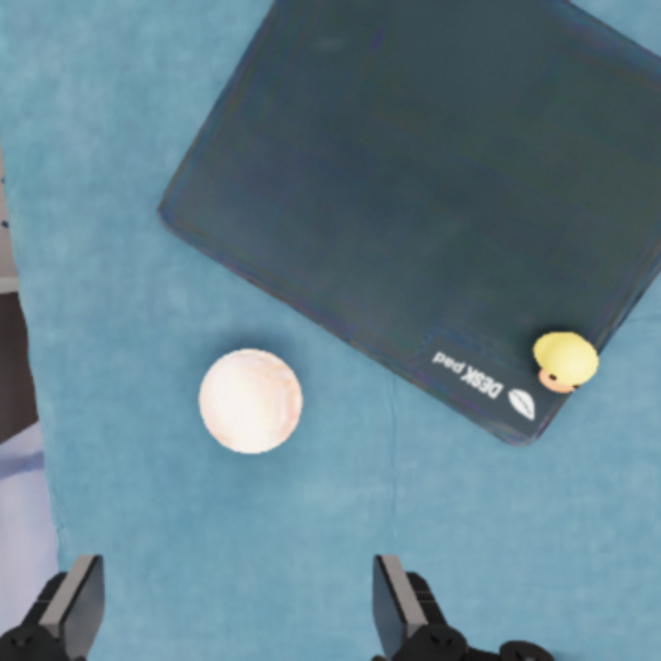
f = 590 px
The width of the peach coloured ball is 62 mm.
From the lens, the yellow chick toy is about 354 mm away.
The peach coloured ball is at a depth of 351 mm.
